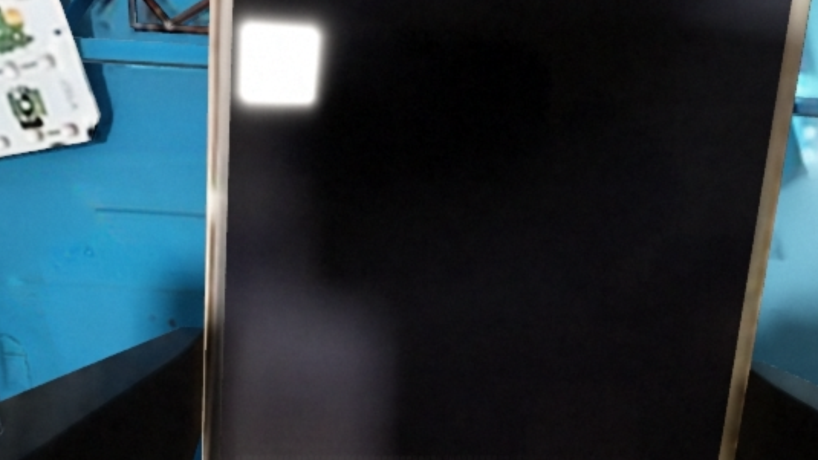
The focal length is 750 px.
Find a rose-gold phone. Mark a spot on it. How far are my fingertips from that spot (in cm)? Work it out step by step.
Where the fingertips would meet: pixel (456, 377), depth ~ 11.0 cm
Rose-gold phone: pixel (511, 197), depth ~ 9.7 cm
Forward = object depth - fingertip depth = 9.7 - 11.0 = -1.3 cm
Right of the fingertips ~ 0.7 cm
Down from the fingertips ~ -2.5 cm
Distance = sqrt(forward**2 + right**2 + down**2) = sqrt((-1.3)**2 + 0.7**2 + (-2.5)**2) = 2.9 cm
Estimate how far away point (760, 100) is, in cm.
9.6
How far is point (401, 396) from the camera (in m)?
0.10
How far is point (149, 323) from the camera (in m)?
0.19
